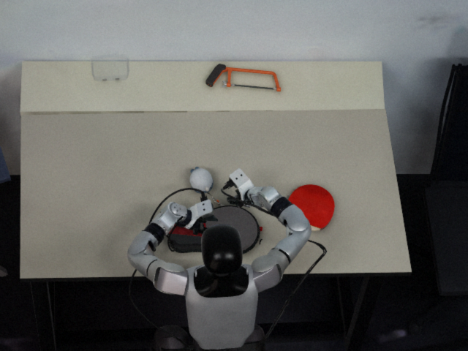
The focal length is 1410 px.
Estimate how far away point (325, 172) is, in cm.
455.1
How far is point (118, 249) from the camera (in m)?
4.366
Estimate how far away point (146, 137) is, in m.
4.582
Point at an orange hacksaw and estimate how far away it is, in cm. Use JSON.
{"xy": [216, 74], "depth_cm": 469.9}
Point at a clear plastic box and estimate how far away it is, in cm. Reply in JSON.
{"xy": [115, 68], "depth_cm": 466.8}
